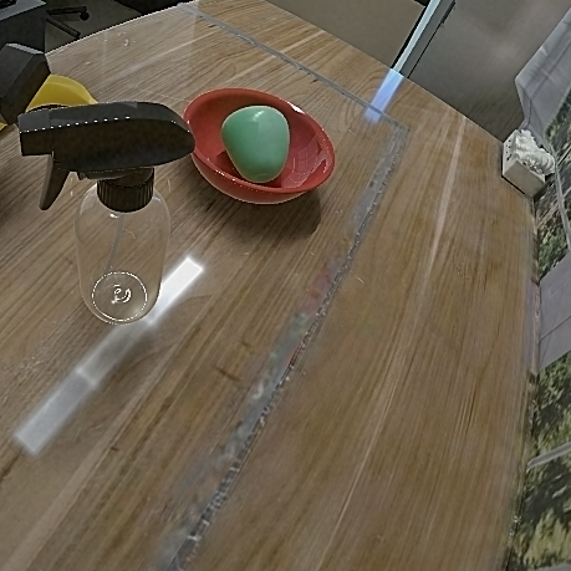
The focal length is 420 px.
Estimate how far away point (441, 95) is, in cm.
192.0
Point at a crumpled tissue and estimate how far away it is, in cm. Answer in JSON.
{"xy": [545, 164], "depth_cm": 64.0}
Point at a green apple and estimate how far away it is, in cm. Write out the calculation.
Pixel: (244, 141)
Opposite edges: (242, 108), (276, 176)
Size in the image = √((276 − 242)² + (176 − 108)²) = 76 px
True size ≈ 7.6 cm
Distance = focal length × true size / size in the image = 420 × 7.6 / 76 = 42.0 cm
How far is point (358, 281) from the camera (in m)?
0.41
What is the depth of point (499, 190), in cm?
64.2
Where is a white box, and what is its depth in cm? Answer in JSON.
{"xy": [515, 176], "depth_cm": 66.0}
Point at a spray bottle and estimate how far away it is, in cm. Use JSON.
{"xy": [132, 241], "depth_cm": 22.1}
